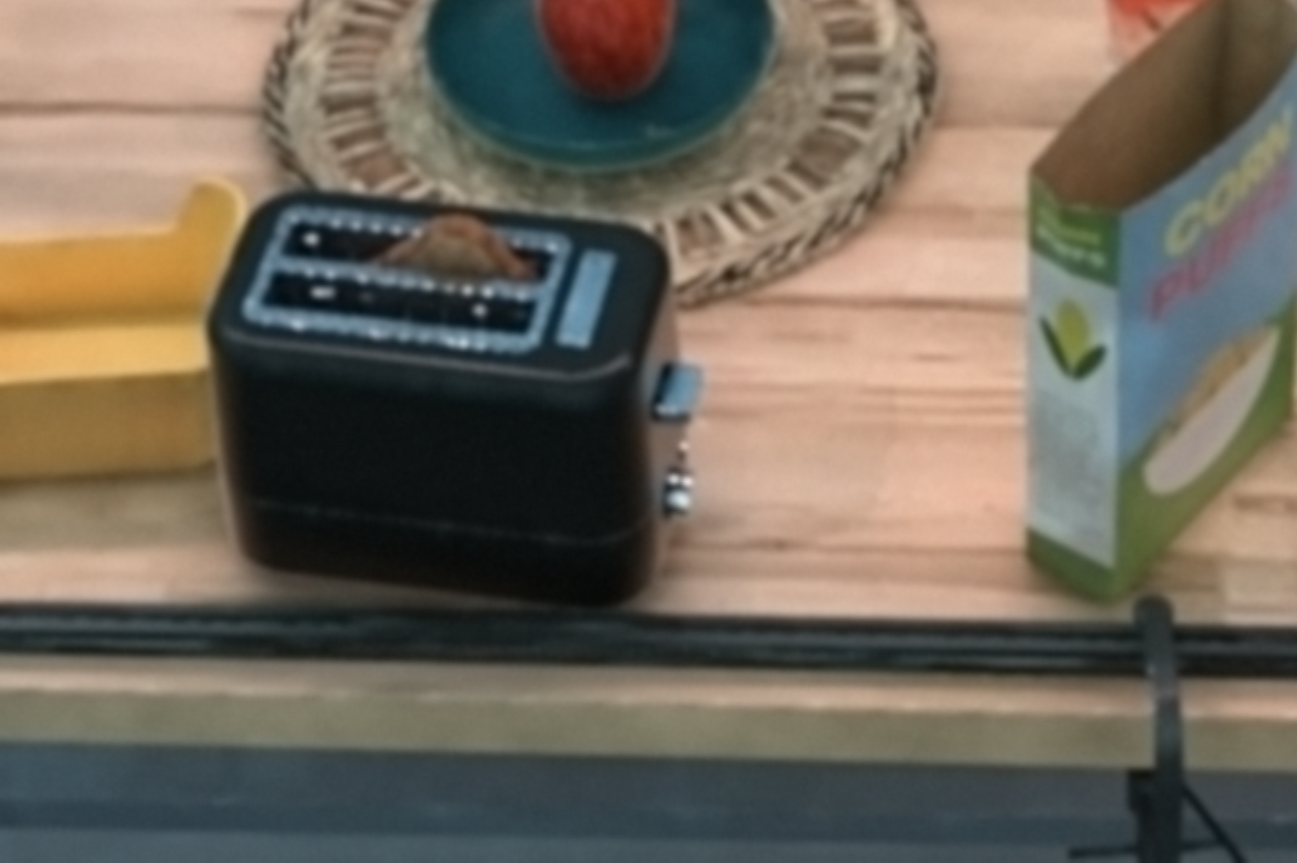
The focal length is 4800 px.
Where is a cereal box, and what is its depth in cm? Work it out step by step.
Pixel: (1146, 339)
Opposite edges: (1148, 566), (1176, 20)
Size in the image = sqrt((1176 - 1148)^2 + (566 - 20)^2) = 547 px
Physical size ≈ 28.2 cm
Depth = focal length * physical size / size in the image = 4800 * 28.2 / 547 = 247.5 cm
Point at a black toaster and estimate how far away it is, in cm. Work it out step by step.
Pixel: (543, 383)
Opposite edges: (209, 371), (688, 424)
Size in the image = sqrt((688 - 209)^2 + (424 - 371)^2) = 482 px
Physical size ≈ 23.3 cm
Depth = focal length * physical size / size in the image = 4800 * 23.3 / 482 = 232.0 cm
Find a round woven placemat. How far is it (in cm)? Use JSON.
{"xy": [781, 92], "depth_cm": 267.9}
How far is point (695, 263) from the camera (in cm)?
257.2
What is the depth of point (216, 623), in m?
2.363
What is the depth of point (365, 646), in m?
2.367
